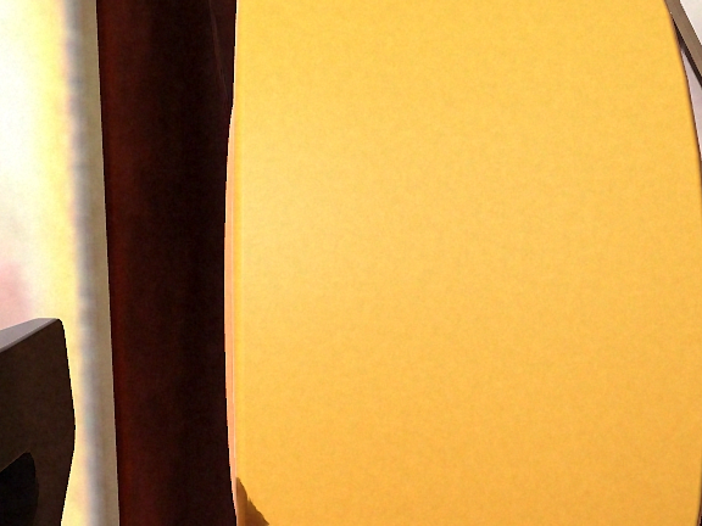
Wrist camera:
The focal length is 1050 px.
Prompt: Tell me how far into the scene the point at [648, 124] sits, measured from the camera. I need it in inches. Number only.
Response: 4.8

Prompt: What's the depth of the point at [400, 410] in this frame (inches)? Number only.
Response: 4.6

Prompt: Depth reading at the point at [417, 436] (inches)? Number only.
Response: 4.6

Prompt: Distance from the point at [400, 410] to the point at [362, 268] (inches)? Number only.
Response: 0.6

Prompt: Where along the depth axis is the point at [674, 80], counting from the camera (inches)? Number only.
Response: 4.9

